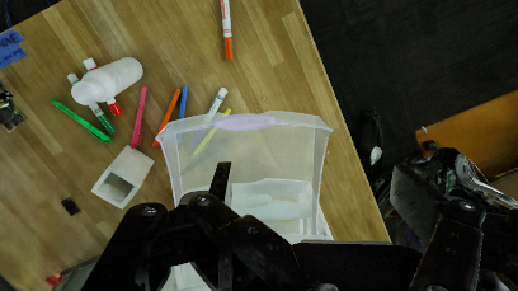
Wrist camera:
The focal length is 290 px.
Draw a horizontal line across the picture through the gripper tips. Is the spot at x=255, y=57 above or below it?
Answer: above
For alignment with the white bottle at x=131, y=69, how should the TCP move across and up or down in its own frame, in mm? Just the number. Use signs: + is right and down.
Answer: (-255, -19)
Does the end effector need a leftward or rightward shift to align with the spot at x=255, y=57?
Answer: left
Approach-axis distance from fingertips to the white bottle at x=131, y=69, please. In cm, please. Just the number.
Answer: 35.8
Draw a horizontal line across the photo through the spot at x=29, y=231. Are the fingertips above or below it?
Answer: above
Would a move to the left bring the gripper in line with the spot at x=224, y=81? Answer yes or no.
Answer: yes
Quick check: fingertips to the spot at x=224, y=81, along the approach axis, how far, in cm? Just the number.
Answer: 42.5
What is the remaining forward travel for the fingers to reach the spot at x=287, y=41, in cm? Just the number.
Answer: 42.8
